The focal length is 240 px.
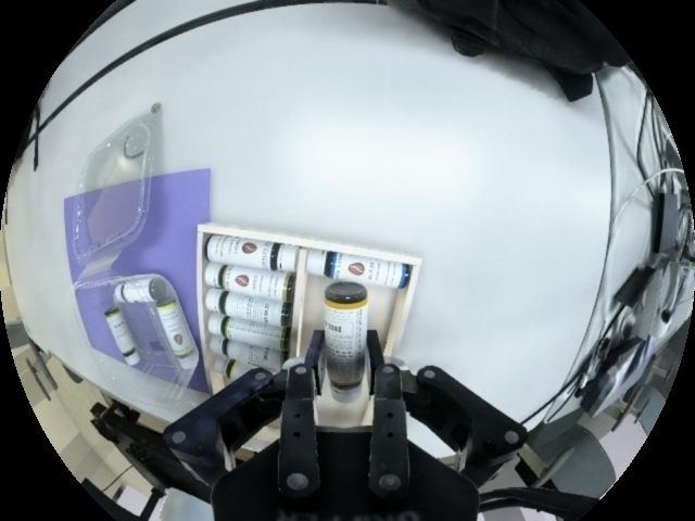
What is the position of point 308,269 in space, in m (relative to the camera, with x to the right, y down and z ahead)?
(-0.029, 0.007, 0.178)

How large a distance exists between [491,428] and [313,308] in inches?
6.67

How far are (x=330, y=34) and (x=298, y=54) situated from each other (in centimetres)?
3.8

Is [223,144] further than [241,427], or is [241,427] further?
[223,144]

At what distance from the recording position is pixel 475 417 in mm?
68

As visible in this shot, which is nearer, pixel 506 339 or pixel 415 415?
pixel 415 415

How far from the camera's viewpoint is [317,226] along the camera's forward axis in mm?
195

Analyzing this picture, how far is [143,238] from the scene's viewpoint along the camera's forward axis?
192mm

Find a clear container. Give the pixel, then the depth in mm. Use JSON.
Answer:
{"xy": [106, 176], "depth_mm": 160}

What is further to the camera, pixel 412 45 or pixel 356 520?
pixel 412 45

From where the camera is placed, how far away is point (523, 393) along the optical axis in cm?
24.7

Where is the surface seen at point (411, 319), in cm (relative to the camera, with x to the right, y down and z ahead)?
(5.9, 5.5, 21.4)

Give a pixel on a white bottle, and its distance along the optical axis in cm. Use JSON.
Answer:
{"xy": [350, 347], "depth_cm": 12.2}

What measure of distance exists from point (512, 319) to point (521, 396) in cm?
15.9

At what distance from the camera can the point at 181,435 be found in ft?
0.178

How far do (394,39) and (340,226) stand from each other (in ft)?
0.623

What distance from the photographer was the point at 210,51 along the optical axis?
15.1 centimetres

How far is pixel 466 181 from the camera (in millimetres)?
186

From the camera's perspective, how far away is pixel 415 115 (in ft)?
0.568
